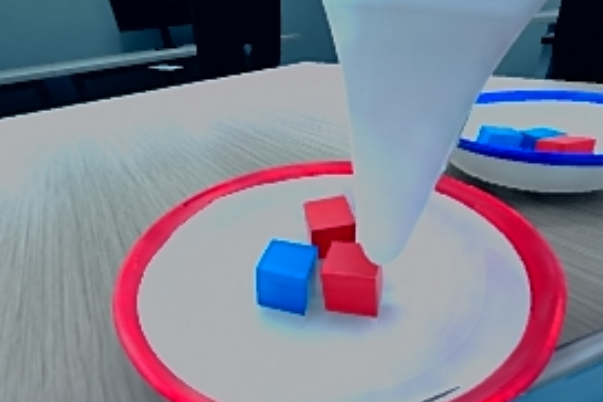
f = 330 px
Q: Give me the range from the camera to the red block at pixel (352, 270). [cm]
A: 11.5 cm.
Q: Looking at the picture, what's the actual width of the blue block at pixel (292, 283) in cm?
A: 2.3 cm.
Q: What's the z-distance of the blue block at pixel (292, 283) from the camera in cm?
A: 11.9 cm.
